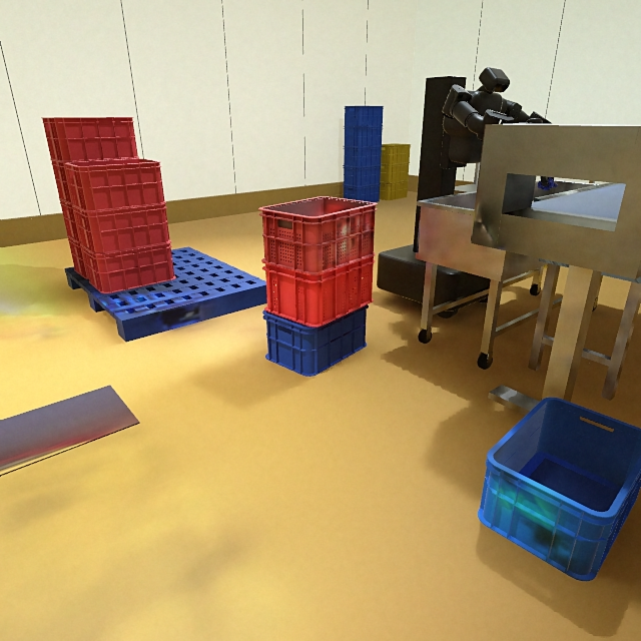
Question: How much distance separates the camera from the red plastic crate at (313, 240) (metres)? Digits only.
Answer: 2.03

Question: I want to know how far the stacked red crate at (341, 287) is from the camera. Report lengths in metres. Digits only.
Answer: 2.25

Question: Checking: how far is pixel (478, 338) from my camera right now (metres)? Digits only.
Answer: 2.65

Question: Pixel (545, 390) is how far from the camera (metres)? Digits only.
Answer: 1.88

Question: What's the difference between how far pixel (544, 293) is and how far pixel (465, 493) is from the camera (metres)? Digits only.
Answer: 0.61

